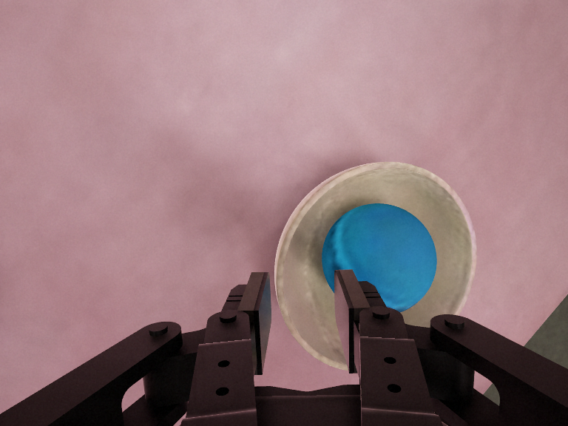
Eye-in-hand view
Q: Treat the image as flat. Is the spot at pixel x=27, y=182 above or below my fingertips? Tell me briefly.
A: In the image, the spot at pixel x=27, y=182 is above the fingertips.
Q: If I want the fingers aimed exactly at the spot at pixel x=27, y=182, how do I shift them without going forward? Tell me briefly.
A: Translate 148 mm left and 37 mm up.
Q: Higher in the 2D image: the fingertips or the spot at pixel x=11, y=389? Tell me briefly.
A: The fingertips are higher in the 2D image.
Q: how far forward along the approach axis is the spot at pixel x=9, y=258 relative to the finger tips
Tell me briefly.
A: The spot at pixel x=9, y=258: 61 mm.
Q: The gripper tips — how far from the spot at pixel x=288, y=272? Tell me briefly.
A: 79 mm from the fingertips.
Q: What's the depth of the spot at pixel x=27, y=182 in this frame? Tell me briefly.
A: Close to 210 mm.
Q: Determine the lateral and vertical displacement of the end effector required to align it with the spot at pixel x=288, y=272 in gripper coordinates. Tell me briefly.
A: Move 7 mm left and 17 mm down.
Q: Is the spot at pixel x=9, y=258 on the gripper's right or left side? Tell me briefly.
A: Left, no doubt.
